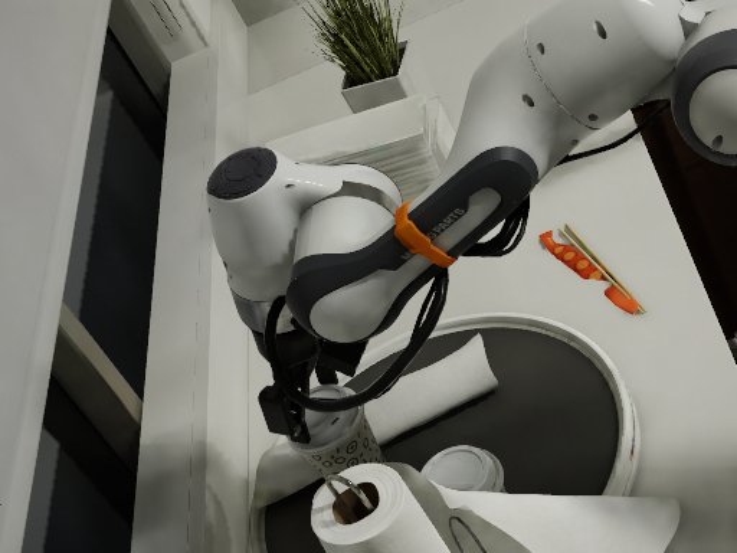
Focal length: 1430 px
In camera coordinates, the orange utensil packet @ x=577, y=262 has a depth of 1.76 m.
distance from the orange utensil packet @ x=577, y=262 to the green potted plant @ x=369, y=87 is roughly 0.44 m
In the depth comparison of the surface at x=48, y=7 and the surface at x=468, y=39, the closer one is the surface at x=48, y=7.
Taking depth into account, the surface at x=468, y=39 and the surface at x=659, y=159 are 0.37 m apart.
The distance from the camera to the green potted plant @ x=369, y=87 is 2.02 m.
From the camera's viewpoint, the farther of the surface at x=556, y=362 and the surface at x=91, y=101 is the surface at x=91, y=101.
